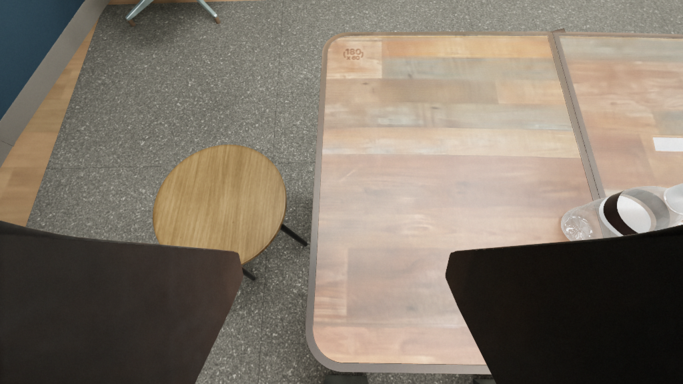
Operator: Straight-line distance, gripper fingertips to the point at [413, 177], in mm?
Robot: Estimated at 397 millimeters.
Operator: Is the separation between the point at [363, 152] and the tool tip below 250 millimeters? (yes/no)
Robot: no
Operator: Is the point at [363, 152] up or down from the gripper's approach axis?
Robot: For pointing at the point at [363, 152], the required vertical shift in the tool frame is down.
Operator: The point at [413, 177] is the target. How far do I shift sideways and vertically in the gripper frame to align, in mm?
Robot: The gripper should go 119 millimeters right and 135 millimeters down.
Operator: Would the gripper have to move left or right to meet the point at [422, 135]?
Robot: It's right for the point at [422, 135].
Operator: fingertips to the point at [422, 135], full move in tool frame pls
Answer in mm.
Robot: In the tool frame, the offset from the fingertips to the point at [422, 135] is 141 millimeters right, 82 millimeters down and 413 millimeters forward.
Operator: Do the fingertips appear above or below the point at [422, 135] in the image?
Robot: The fingertips appear below the point at [422, 135] in the image.
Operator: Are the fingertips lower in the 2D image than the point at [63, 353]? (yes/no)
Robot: No.
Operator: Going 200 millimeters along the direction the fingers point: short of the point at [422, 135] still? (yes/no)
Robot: yes
